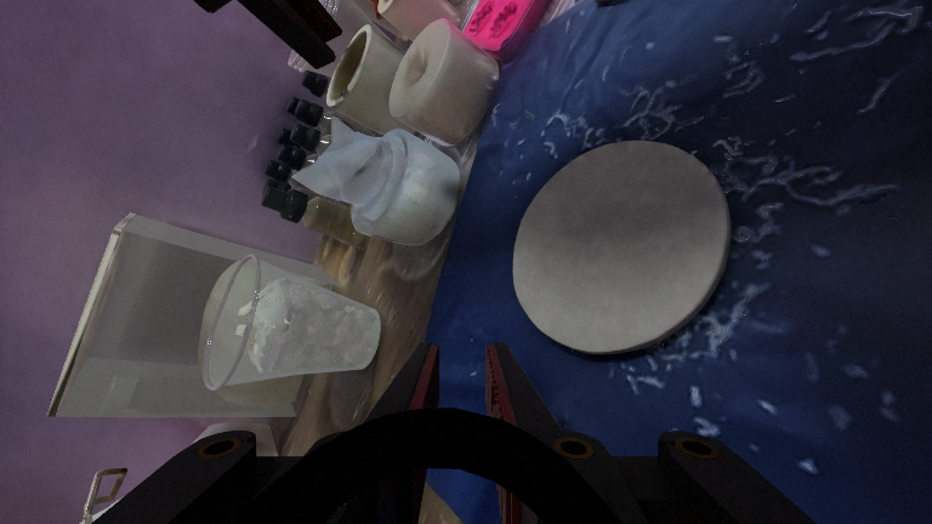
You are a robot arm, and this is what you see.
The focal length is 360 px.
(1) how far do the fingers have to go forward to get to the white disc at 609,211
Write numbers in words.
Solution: Thirty-six millimetres
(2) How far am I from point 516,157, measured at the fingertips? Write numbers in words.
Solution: One hundred fifty-five millimetres
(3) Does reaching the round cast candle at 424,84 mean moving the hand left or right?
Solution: Left
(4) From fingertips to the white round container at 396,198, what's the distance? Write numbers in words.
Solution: One hundred forty-five millimetres
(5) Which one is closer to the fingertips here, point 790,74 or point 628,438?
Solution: Point 628,438
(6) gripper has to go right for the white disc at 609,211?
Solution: Yes
